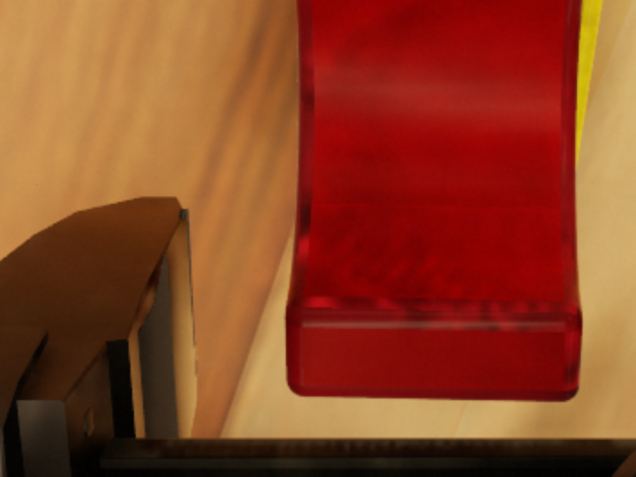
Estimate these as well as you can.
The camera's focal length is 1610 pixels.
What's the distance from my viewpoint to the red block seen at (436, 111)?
16.9 centimeters.

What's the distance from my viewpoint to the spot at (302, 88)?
17.0 centimeters.

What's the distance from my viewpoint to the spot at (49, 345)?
12.9 centimeters.

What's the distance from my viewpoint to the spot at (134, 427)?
13.3 centimeters.

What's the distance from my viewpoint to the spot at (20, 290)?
13.9 centimeters.

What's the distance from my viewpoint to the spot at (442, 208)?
16.8 centimeters.

